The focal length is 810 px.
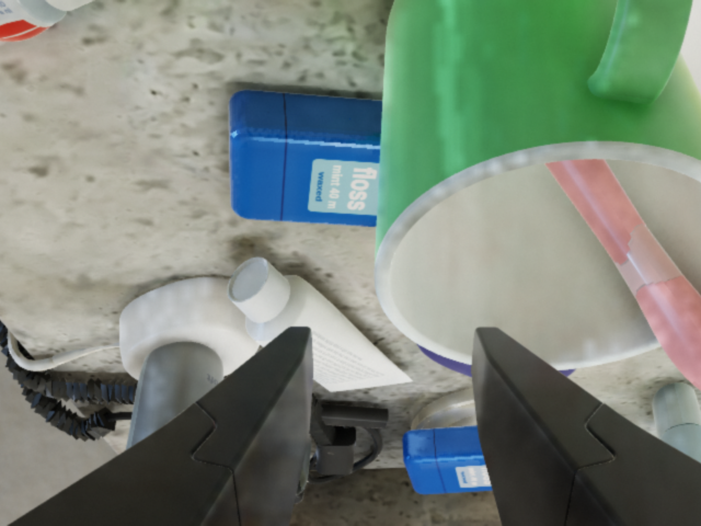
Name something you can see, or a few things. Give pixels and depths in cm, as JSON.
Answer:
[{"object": "toothbrush", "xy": [676, 320], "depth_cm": 16.8}]

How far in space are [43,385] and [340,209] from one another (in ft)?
0.642

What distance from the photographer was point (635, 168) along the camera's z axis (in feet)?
0.674

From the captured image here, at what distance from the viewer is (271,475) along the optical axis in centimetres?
11.1

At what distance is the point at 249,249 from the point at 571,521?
0.221m

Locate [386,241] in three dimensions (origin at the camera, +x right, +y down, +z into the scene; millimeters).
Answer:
(7, -4, 158)

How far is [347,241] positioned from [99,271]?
9.8 cm

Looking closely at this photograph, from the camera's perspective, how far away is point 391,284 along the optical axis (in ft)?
0.570

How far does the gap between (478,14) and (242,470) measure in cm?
11.2

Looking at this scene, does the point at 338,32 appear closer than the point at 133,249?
Yes

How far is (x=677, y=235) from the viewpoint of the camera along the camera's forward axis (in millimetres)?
186

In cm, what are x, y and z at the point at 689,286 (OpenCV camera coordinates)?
(7.1, 0.5, 17.0)

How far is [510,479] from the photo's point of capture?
0.387 feet

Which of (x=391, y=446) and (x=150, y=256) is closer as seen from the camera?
(x=150, y=256)

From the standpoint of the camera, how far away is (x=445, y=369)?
0.371 metres

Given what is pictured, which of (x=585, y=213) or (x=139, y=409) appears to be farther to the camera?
(x=139, y=409)

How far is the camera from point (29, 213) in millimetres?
289

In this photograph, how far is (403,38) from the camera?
18.8cm
